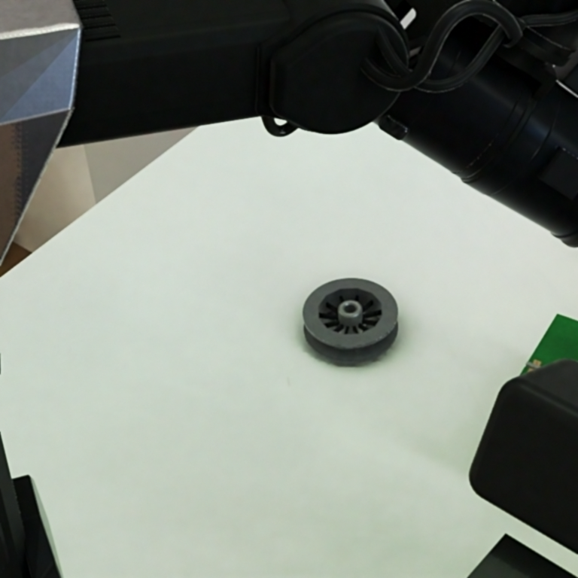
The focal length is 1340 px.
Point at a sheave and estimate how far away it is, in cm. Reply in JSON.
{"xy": [319, 339], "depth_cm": 93.5}
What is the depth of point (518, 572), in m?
0.335
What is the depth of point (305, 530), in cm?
84.6
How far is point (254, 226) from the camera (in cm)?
105.2
